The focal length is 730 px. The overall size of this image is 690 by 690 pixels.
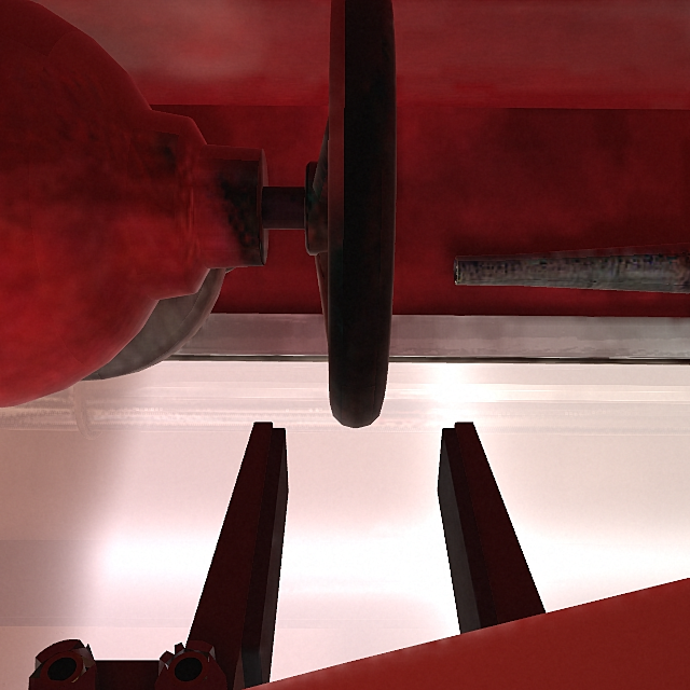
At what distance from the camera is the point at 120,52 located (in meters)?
0.452

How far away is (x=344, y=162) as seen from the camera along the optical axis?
0.472ft

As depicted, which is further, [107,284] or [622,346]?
[622,346]

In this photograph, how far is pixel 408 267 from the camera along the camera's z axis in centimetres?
62.3

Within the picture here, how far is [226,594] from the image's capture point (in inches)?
4.91

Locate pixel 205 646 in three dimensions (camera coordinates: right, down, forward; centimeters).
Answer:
(-2.1, 4.5, 11.0)

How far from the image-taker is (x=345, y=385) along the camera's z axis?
16.6 cm

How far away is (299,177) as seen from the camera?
0.614 meters

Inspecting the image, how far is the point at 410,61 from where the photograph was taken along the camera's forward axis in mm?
468

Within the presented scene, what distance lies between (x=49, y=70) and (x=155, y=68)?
351 mm

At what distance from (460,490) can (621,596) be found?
0.087 metres

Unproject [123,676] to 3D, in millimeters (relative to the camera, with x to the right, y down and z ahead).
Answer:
(-34, 50, 111)

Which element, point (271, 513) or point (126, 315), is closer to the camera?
point (271, 513)

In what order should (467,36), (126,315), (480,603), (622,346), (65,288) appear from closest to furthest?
(480,603)
(65,288)
(126,315)
(467,36)
(622,346)

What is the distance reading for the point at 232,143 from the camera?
0.610 m

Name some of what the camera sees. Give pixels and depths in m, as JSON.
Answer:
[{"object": "grey fire nozzle", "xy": [472, 270], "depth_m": 0.568}]

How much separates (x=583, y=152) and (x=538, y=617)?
0.609 m

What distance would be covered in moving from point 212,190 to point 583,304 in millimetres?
501
